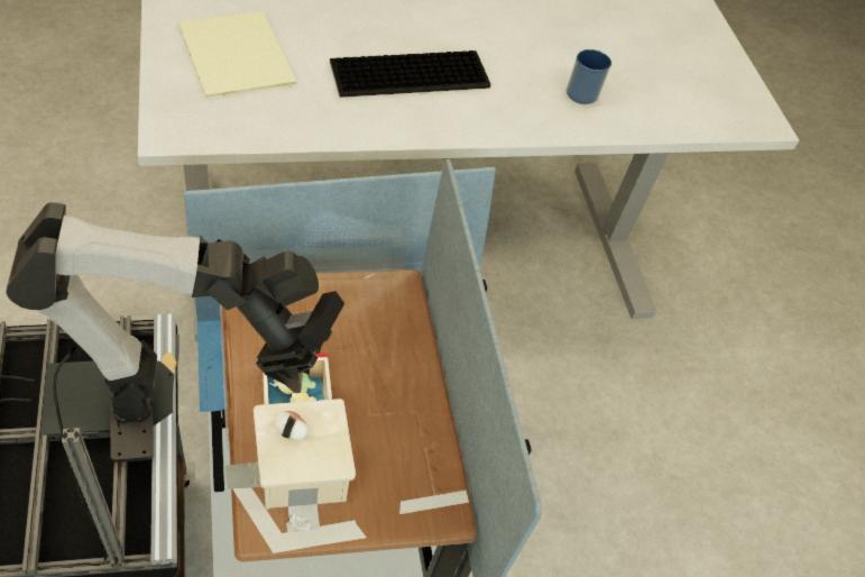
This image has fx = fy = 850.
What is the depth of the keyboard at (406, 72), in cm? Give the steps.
Physical size: about 35.6 cm
Endpoints: (334, 77), (484, 68)
Size in the image = sqrt((484 - 334)^2 + (77 - 68)^2) = 150 px
Depth = focal length * physical size / size in the image = 850 * 35.6 / 150 = 201.7 cm
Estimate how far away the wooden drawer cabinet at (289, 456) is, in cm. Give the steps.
Physical size: about 21.1 cm
Endpoints: (285, 403), (295, 531)
Size in the image = sqrt((295 - 285)^2 + (531 - 403)^2) = 128 px
Depth = focal length * physical size / size in the image = 850 * 21.1 / 128 = 140.1 cm
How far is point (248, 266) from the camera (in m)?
1.208
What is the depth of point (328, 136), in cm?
186.1
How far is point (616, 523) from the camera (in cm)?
218.7
